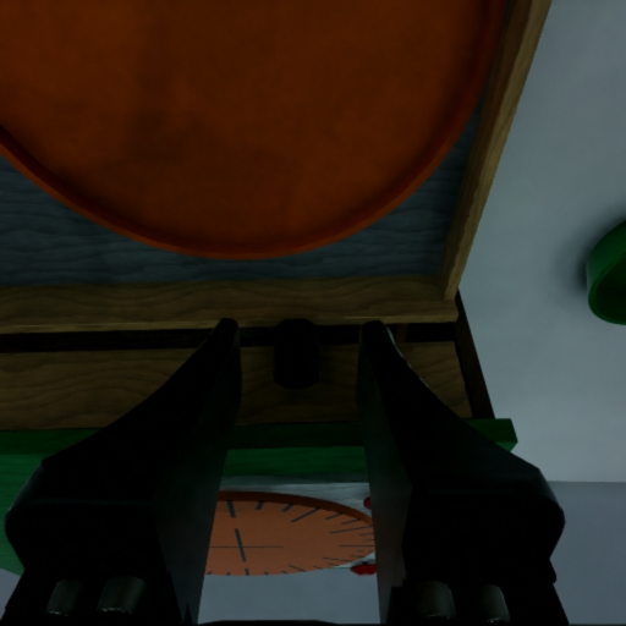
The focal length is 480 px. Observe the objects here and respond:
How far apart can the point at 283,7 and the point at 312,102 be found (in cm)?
2.4

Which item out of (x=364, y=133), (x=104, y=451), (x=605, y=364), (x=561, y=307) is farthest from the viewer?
(x=605, y=364)

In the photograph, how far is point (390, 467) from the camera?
88 millimetres

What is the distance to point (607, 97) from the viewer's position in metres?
0.178

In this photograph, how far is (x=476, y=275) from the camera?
251 millimetres

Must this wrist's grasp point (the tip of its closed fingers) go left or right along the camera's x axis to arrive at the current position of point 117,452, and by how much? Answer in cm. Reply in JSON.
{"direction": "left", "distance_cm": 2.7}

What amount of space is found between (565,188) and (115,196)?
18.3 cm

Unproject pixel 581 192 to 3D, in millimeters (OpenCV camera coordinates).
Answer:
(118, -53, 211)

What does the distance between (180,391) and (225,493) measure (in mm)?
76

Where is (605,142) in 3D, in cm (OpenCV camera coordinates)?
(11.7, -6.8, 19.2)

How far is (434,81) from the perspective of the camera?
126 millimetres

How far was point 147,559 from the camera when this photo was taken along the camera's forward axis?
74 mm

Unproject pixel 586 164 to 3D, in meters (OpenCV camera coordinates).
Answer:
(0.114, -0.062, 0.200)

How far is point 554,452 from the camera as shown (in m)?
0.437

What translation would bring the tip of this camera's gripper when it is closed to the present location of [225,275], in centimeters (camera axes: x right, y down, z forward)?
(-2.7, -2.6, 3.3)

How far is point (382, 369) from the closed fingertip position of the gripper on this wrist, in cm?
3.8

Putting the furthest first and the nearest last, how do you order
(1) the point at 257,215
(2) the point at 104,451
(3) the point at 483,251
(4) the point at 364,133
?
(3) the point at 483,251 > (1) the point at 257,215 > (4) the point at 364,133 > (2) the point at 104,451

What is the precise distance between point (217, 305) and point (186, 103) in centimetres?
6.6

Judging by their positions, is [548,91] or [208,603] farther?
[208,603]

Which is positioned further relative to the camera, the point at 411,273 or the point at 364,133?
the point at 411,273

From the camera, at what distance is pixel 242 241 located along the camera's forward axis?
168 millimetres

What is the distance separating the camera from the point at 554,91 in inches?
6.90

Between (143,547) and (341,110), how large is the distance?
0.113 meters

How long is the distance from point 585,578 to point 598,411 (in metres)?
0.198

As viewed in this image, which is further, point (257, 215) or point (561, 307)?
point (561, 307)

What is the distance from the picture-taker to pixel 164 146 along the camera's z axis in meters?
0.139

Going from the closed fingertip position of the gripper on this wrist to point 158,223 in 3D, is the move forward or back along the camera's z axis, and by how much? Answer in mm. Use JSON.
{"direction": "forward", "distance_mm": 21}
